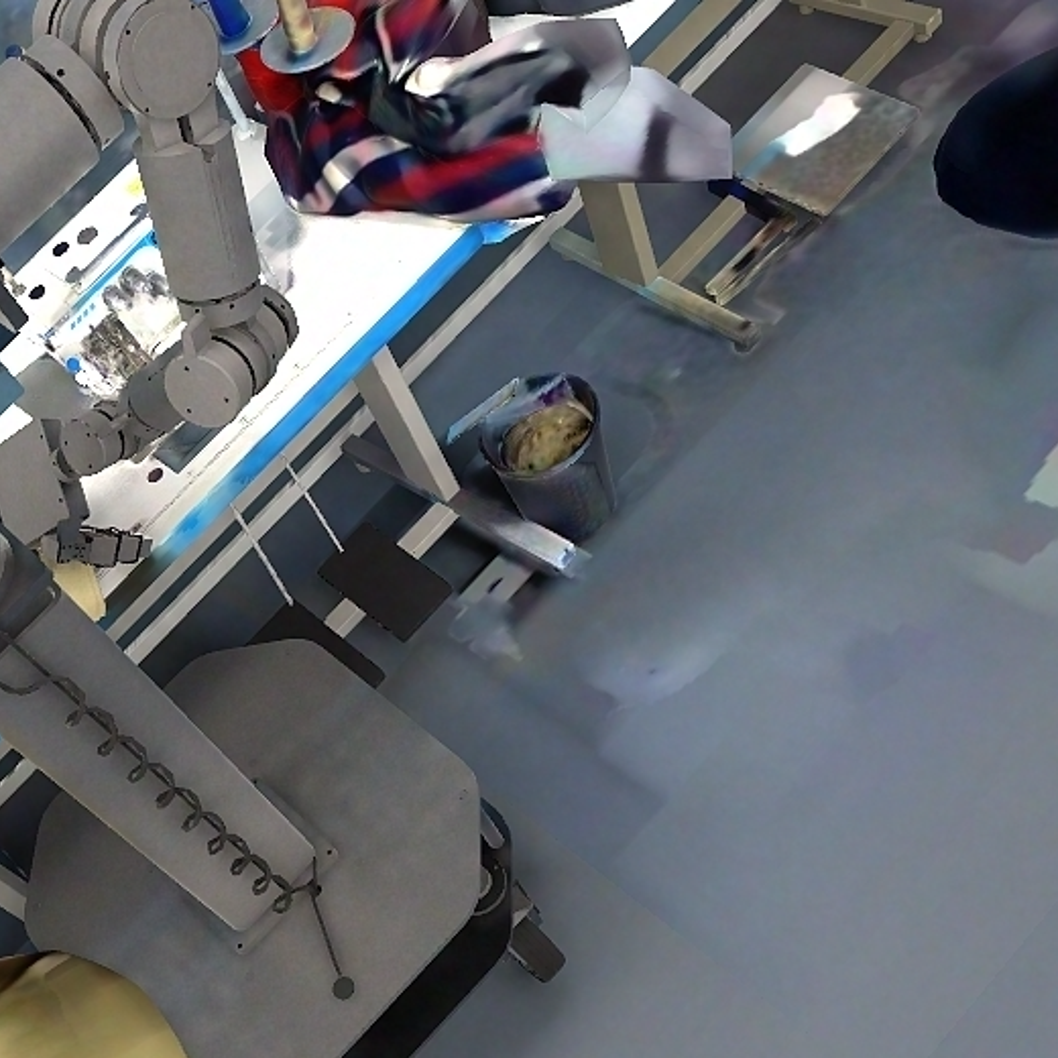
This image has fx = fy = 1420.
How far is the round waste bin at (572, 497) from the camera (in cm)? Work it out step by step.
Actual span ≈ 20.6 cm
Opposite edges: (509, 494), (598, 402)
Span in the image = √((598 - 509)² + (494 - 402)²) = 128 px
Distance = focal length · actual span / span in the image = 1420 · 20.6 / 128 = 228.5 cm
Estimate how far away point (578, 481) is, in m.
2.278
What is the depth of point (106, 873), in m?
1.918
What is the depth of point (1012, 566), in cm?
209.0
